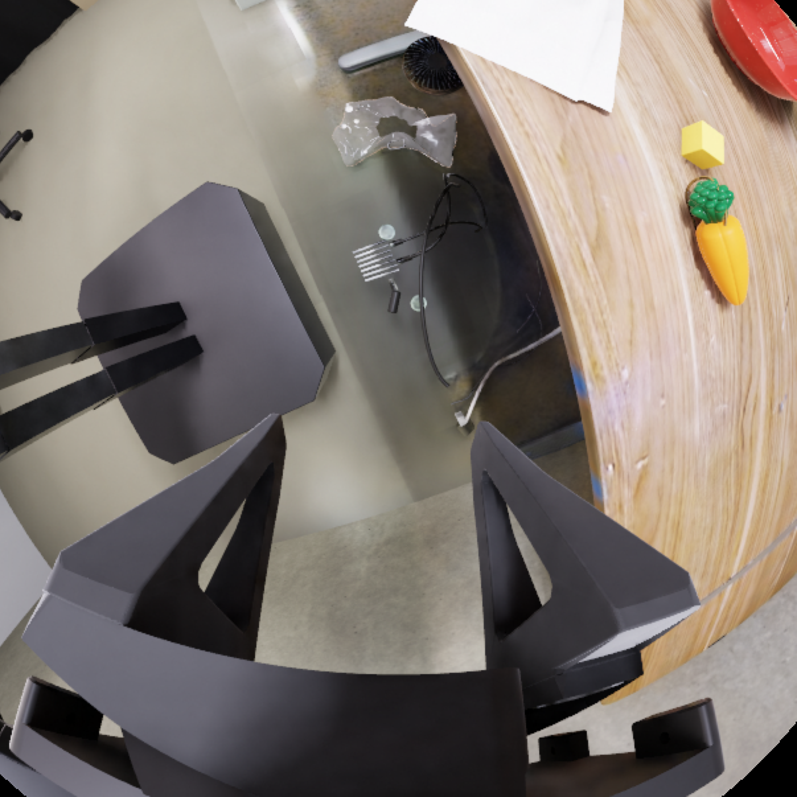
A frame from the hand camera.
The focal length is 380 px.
the orange toy vegetable left/right of gripper	Right
the yellow block offset from gripper (L/R)	0.23 metres to the right
the white cloth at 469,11 lateral side relative to the gripper	Right
the yellow block depth (from camera)	0.16 metres
left/right shift for the point at 628,81	0.18 metres to the right
gap fingertips the point at 596,209	0.22 metres
fingertips to the white cloth along approach axis	0.20 metres
